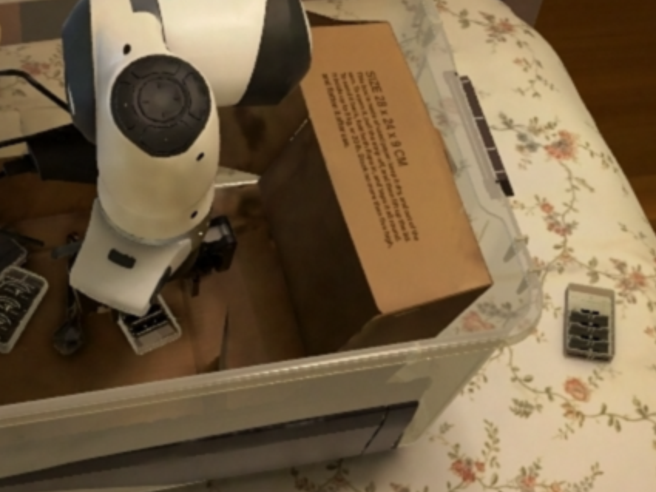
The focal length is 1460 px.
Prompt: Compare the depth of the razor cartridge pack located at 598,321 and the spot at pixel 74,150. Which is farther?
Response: The razor cartridge pack located at 598,321

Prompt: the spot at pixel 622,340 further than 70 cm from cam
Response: Yes

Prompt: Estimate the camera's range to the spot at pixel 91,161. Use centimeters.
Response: About 114.4 cm

